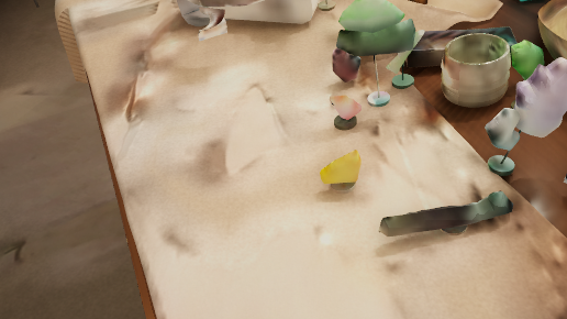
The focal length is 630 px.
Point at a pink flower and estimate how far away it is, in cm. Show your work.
Position in the image: (348, 108)
Edges: (344, 94), (347, 129)
Apparent size = √((347 − 344)² + (129 − 94)²) = 35 px
Actual size ≈ 3.6 cm
Depth = focal length × actual size ÷ apparent size = 630 × 3.6 ÷ 35 = 64.8 cm
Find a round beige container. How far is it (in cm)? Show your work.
Position in the image: (467, 77)
Edges: (475, 33), (475, 107)
Apparent size = 107 − 33 = 74 px
Actual size ≈ 8.0 cm
Depth = focal length × actual size ÷ apparent size = 630 × 8.0 ÷ 74 = 68.1 cm
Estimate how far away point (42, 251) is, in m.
1.741
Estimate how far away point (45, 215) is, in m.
1.847
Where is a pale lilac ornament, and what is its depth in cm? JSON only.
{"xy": [553, 91], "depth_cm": 50.0}
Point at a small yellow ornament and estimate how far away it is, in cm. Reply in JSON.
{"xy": [337, 177], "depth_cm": 56.8}
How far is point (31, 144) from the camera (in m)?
2.115
